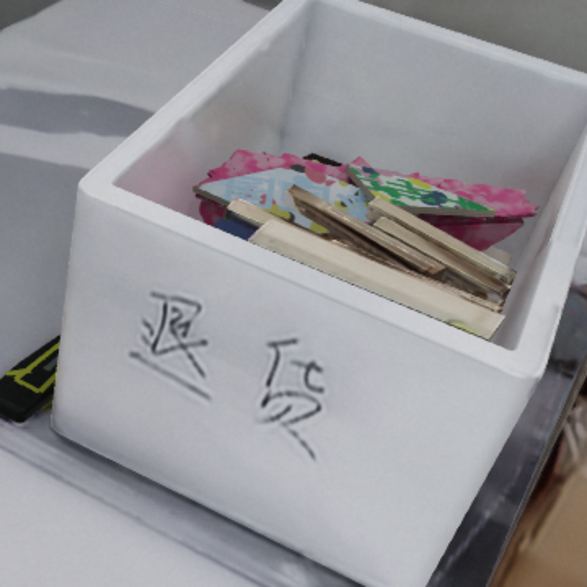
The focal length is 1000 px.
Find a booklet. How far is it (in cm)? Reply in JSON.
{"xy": [463, 269], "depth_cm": 61.6}
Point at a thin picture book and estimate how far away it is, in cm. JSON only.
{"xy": [431, 199], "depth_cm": 70.8}
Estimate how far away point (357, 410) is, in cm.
56.6
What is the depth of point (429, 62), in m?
0.83
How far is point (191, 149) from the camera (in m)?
0.70
